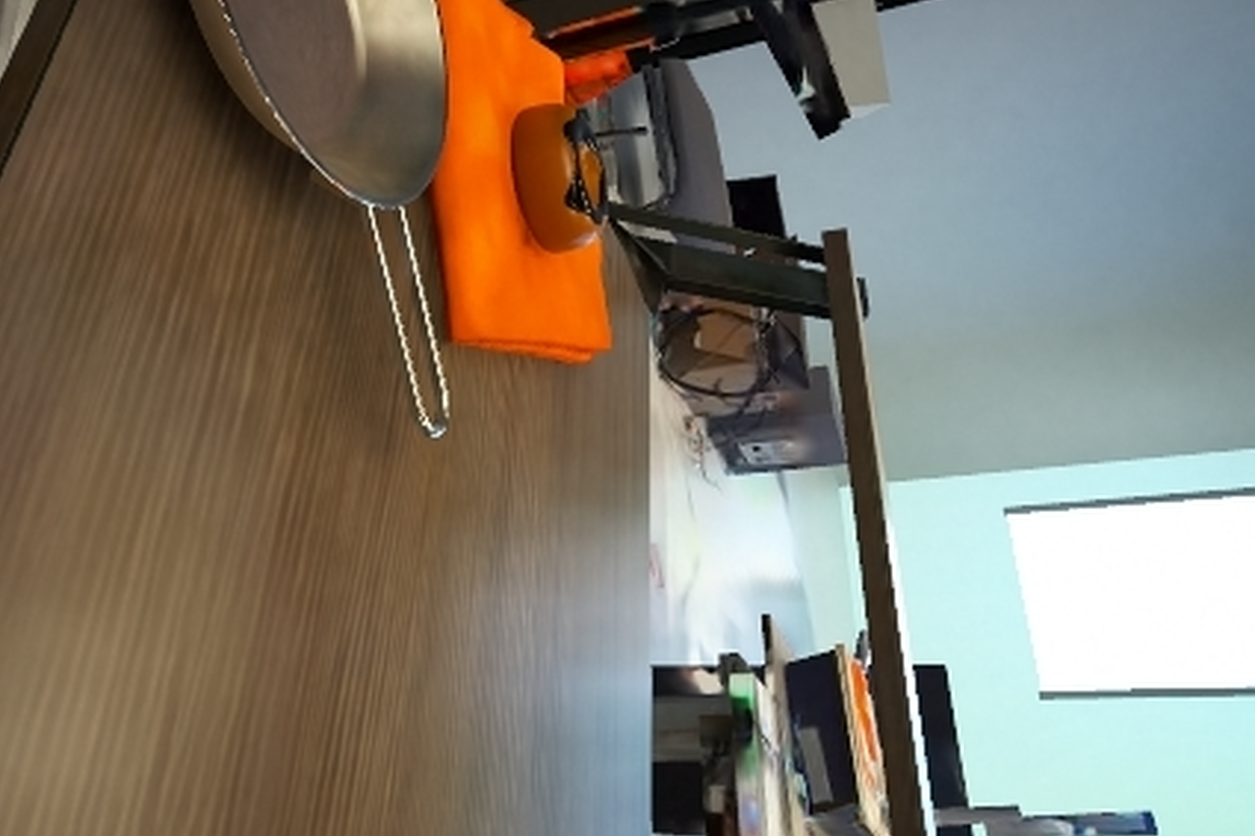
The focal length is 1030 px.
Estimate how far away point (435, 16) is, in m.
0.357
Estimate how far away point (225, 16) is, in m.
0.238
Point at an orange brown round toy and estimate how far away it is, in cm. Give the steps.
Pixel: (562, 184)
Endpoints: (544, 103), (573, 250)
Size in the image = √((573 - 544)² + (250 - 103)²) = 150 px
Real size ≈ 6.1 cm
Depth = focal length · real size / size in the image = 1030 · 6.1 / 150 = 41.9 cm
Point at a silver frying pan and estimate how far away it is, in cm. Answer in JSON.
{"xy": [367, 31], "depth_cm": 34.9}
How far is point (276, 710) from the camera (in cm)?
25.6
